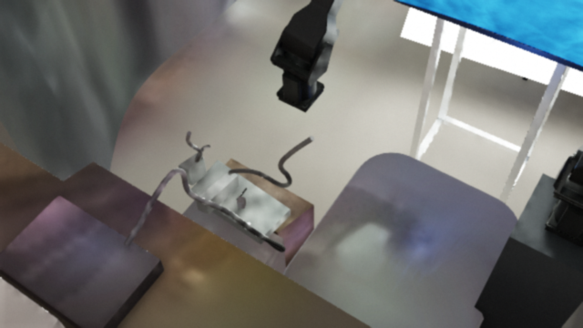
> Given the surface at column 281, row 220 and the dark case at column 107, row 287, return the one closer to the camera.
The dark case at column 107, row 287.
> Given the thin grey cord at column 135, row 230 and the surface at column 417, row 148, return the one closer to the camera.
The thin grey cord at column 135, row 230.
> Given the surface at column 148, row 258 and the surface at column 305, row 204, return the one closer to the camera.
The surface at column 148, row 258.
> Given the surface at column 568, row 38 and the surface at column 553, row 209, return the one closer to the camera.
The surface at column 553, row 209.
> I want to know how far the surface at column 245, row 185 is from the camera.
1.38 m.
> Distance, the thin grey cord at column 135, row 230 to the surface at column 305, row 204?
0.45 m.
